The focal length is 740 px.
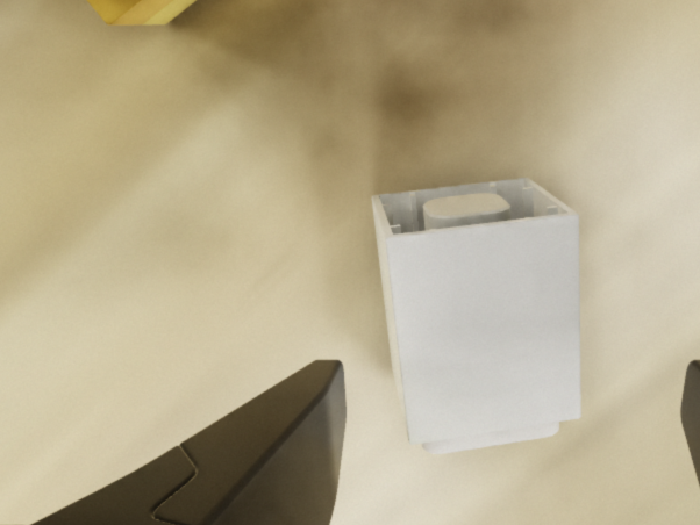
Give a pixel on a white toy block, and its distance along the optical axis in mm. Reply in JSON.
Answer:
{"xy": [463, 313], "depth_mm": 121}

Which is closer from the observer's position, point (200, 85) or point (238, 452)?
point (238, 452)

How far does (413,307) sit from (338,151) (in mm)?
40

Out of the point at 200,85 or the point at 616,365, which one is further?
the point at 616,365

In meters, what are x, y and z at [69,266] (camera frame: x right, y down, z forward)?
(-0.053, 0.001, 0.150)

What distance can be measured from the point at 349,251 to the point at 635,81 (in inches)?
2.59

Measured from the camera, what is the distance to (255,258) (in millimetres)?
151

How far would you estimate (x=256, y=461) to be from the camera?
75 mm

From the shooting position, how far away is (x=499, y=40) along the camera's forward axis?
0.140 meters

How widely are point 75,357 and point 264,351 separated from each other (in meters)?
0.037

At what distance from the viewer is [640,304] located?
6.19 inches

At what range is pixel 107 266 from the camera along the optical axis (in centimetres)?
15.0

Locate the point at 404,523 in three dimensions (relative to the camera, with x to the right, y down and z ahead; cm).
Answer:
(1.3, 6.2, 17.1)

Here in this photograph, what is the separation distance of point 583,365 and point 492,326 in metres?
0.050

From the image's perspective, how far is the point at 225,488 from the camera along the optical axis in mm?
69

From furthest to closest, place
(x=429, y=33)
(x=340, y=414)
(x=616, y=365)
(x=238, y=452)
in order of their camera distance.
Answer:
(x=616, y=365) → (x=429, y=33) → (x=340, y=414) → (x=238, y=452)

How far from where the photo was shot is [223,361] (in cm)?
15.7

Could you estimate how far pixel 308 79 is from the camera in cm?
14.1
